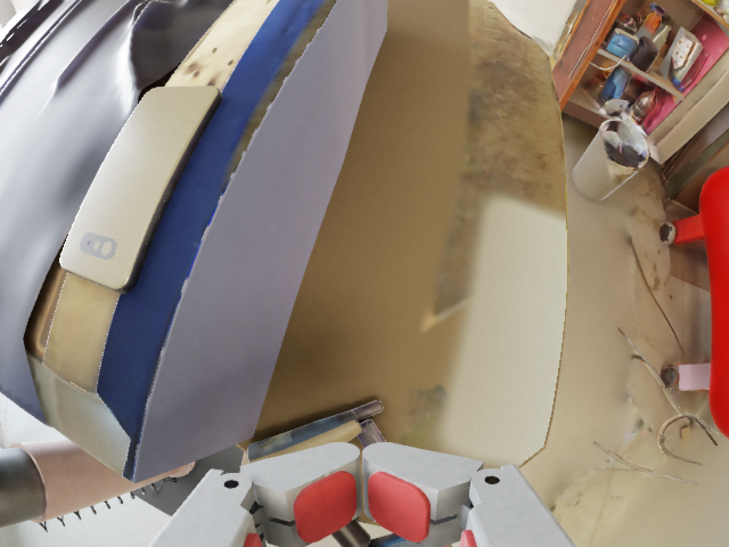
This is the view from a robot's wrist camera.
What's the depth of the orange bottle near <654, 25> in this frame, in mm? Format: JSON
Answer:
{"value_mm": 787}
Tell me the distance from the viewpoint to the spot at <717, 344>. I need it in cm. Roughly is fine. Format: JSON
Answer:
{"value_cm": 88}
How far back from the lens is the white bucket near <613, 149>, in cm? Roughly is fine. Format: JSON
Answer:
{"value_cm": 117}
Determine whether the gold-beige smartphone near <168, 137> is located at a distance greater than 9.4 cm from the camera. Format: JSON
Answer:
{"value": true}
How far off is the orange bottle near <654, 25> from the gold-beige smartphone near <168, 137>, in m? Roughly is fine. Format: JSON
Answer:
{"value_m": 1.68}
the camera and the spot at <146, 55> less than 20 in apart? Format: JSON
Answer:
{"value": true}
